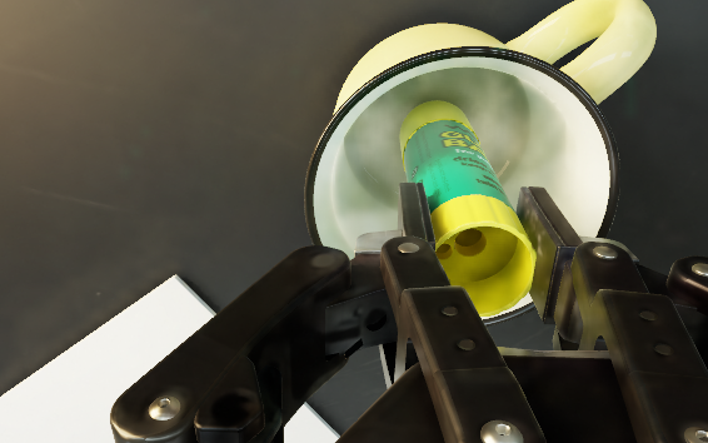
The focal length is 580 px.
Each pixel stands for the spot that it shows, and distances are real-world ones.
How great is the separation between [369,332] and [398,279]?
18mm

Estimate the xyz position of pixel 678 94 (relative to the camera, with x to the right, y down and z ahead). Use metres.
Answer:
(0.138, -0.054, 0.251)

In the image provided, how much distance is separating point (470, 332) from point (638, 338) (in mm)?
26

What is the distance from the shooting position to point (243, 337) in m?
0.096

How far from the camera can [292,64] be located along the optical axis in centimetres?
24.8

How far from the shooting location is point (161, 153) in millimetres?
266

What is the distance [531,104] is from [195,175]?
0.498 feet

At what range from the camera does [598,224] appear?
0.604 feet

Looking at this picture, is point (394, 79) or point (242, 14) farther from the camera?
point (242, 14)

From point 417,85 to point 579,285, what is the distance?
144mm

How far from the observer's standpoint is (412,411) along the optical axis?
0.280ft

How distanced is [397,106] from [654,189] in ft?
0.417

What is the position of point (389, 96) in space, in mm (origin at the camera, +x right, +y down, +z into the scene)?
(15, -52, 246)

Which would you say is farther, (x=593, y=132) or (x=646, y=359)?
(x=593, y=132)

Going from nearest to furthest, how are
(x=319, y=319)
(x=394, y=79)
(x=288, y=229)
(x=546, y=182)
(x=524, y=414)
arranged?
(x=524, y=414) → (x=319, y=319) → (x=394, y=79) → (x=546, y=182) → (x=288, y=229)

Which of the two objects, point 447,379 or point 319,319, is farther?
point 319,319

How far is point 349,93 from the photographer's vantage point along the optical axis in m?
0.197

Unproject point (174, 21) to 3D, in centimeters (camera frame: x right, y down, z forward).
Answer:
(-7.4, -8.2, 24.1)

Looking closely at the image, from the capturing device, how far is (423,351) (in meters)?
0.090

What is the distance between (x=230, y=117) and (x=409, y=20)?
87 mm

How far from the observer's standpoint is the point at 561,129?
0.199 meters

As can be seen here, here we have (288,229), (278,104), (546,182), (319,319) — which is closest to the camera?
(319,319)

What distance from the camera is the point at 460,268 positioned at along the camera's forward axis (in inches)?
6.64
